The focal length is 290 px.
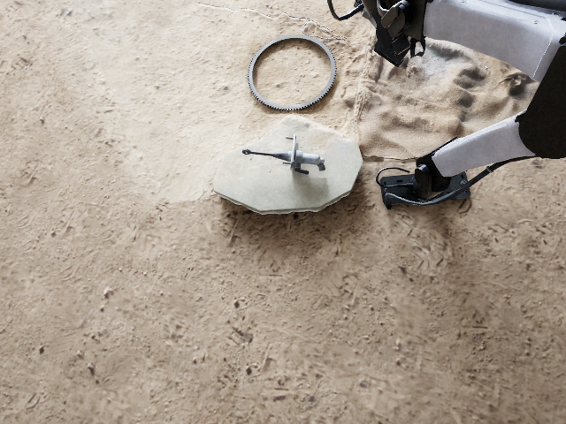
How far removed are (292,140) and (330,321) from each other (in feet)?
1.430

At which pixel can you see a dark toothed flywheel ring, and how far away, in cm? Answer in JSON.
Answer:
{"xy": [261, 53], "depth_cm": 83.2}

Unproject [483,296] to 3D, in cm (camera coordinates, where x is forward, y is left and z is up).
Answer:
(64.3, -44.5, -18.8)

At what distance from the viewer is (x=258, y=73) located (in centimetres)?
82.7

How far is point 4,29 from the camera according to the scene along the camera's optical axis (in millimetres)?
925

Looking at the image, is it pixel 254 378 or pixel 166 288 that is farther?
pixel 166 288

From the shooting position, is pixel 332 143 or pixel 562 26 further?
pixel 332 143

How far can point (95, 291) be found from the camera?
70.8 centimetres

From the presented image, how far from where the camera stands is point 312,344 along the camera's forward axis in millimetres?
644

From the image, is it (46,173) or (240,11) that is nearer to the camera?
(46,173)

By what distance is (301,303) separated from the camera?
2.168ft

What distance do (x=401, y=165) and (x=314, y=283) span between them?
0.361 m

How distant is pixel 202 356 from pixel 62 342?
35.0 cm

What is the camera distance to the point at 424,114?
75.0 cm

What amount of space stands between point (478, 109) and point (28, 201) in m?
1.216

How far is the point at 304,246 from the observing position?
68.1cm

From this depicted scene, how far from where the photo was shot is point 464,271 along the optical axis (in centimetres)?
65.5

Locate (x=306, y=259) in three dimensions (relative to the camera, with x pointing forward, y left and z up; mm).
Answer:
(676, -55, -112)
